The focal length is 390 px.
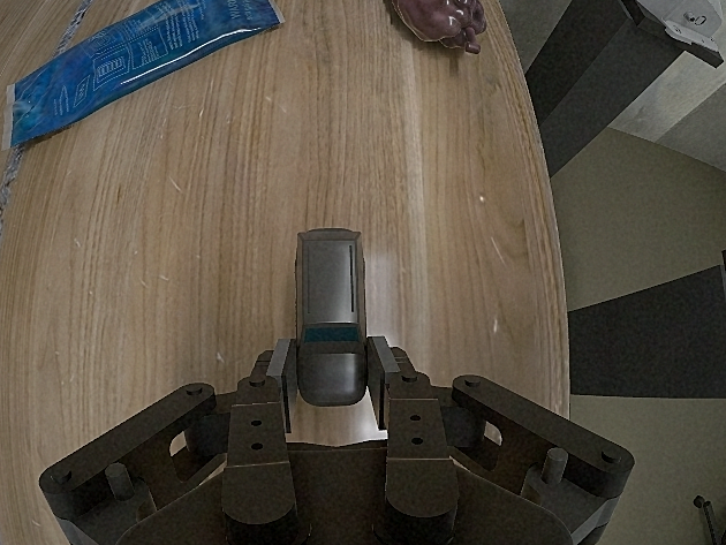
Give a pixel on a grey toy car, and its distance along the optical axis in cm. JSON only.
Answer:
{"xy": [332, 296], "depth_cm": 14.7}

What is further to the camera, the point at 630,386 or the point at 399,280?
the point at 630,386

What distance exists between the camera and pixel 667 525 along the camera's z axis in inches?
40.07

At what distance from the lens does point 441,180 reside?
0.273m

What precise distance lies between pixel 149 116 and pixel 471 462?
31.9 centimetres

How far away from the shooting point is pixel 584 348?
1.787ft

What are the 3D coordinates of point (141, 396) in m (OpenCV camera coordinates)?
(-0.144, 0.080, 0.216)

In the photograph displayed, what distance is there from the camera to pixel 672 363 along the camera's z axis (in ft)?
1.169

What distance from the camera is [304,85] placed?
0.930 ft

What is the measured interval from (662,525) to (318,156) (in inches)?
72.09

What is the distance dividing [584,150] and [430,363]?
59.94 inches

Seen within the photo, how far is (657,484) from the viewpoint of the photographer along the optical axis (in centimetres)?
106.0

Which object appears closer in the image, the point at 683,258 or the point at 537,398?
the point at 537,398

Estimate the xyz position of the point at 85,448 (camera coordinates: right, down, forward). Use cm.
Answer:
(-6.4, 4.0, 6.8)

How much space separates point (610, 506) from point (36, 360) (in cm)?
33.1

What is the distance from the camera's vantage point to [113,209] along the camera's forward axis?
245mm

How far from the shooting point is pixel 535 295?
0.258 meters

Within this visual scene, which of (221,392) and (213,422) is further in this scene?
(221,392)
